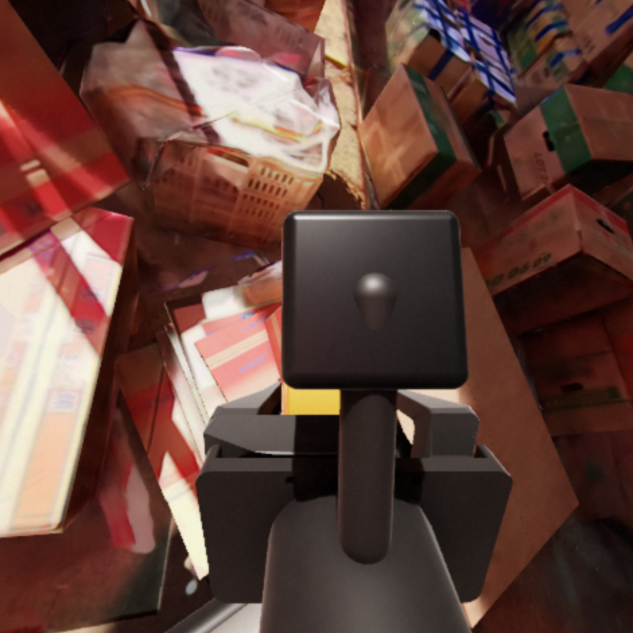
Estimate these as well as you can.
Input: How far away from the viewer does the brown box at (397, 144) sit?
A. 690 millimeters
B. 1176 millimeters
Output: B
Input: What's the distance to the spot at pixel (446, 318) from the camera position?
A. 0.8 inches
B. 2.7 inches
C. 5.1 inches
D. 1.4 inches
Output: B
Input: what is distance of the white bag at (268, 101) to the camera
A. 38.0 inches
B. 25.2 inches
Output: B
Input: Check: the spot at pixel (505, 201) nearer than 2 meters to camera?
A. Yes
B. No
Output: A
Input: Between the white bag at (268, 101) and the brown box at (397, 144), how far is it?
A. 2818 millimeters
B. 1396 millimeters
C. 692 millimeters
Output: C
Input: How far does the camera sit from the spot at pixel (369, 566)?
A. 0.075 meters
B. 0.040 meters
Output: A
